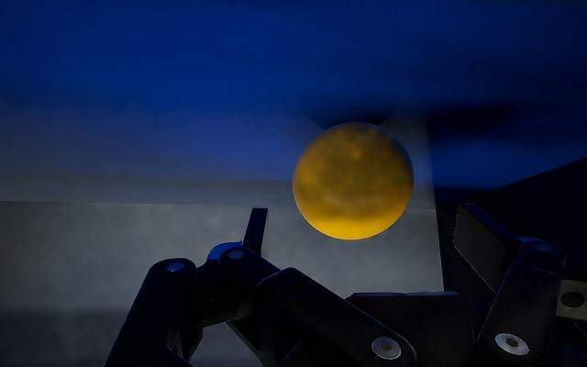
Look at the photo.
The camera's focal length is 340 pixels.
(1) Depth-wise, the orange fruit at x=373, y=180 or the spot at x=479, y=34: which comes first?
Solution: the spot at x=479, y=34
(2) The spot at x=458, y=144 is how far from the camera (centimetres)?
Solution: about 21.2 cm
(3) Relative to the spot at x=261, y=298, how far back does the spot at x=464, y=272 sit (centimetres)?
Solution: about 27.8 cm
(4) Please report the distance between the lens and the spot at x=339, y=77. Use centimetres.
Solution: about 13.8 cm
